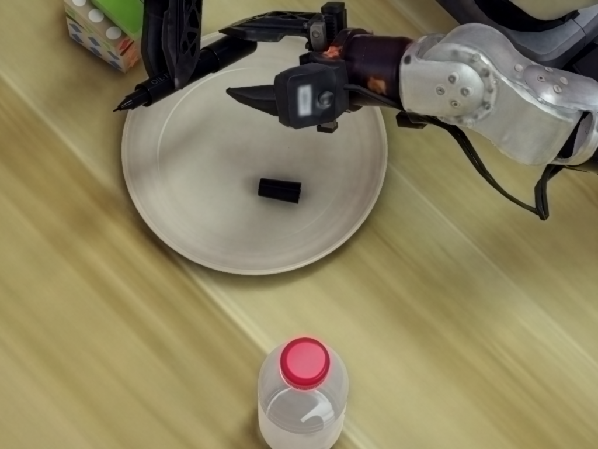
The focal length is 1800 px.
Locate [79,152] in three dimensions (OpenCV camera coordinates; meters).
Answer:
(-0.165, -0.054, 1.347)

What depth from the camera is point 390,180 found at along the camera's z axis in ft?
4.408

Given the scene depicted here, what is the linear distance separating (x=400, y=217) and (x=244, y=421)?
19.2 cm

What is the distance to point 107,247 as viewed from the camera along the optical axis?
132.3cm

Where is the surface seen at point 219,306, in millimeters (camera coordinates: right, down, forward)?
(-58, 60, 1310)

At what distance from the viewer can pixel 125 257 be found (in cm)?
132.1

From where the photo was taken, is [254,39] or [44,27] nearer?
[254,39]

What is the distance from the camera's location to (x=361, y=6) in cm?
139.0

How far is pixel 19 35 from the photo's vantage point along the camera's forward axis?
1377mm

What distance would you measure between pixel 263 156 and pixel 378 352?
6.73 inches

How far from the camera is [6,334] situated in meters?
1.300

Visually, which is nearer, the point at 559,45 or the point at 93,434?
the point at 93,434

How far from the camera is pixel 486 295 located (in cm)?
131.5

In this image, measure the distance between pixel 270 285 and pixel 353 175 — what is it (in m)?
0.105

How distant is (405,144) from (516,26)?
14.3 cm

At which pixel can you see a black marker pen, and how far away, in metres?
(140,96), 1.196 metres

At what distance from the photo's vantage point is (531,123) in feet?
3.762
